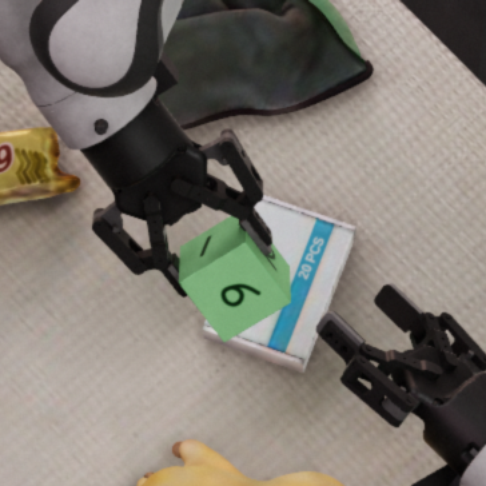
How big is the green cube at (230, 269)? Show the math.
True size: about 9.1 cm
Edges: (206, 230), (262, 320)
Size in pixels = sqrt((262 - 206)^2 + (320 - 230)^2) = 106 px
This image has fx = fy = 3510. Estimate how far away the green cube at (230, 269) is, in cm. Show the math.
Depth = focal length * true size / size in pixels = 3510 * 9.1 / 106 = 301.3 cm
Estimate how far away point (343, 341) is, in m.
2.72
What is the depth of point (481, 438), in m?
2.70
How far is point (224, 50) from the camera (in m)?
3.04
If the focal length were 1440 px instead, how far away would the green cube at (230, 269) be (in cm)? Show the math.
Depth = focal length * true size / size in pixels = 1440 * 9.1 / 106 = 123.6 cm
